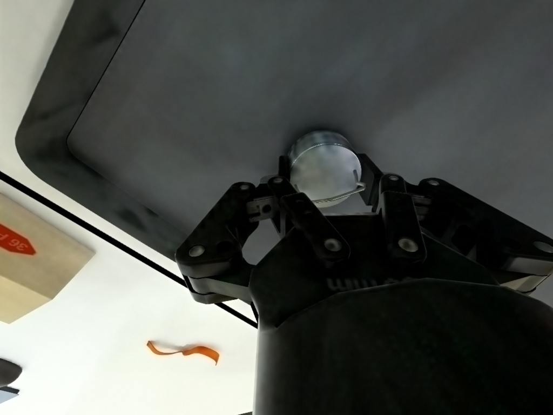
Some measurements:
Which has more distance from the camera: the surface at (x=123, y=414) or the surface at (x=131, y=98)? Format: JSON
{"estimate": "surface at (x=123, y=414)"}
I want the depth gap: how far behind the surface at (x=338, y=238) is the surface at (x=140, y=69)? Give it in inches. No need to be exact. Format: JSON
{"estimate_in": 2}
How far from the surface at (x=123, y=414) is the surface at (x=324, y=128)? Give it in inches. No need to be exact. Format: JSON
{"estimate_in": 38}
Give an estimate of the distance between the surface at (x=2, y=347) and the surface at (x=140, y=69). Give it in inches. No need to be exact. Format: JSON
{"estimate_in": 23}
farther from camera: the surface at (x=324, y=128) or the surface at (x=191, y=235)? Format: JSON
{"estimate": "surface at (x=324, y=128)"}
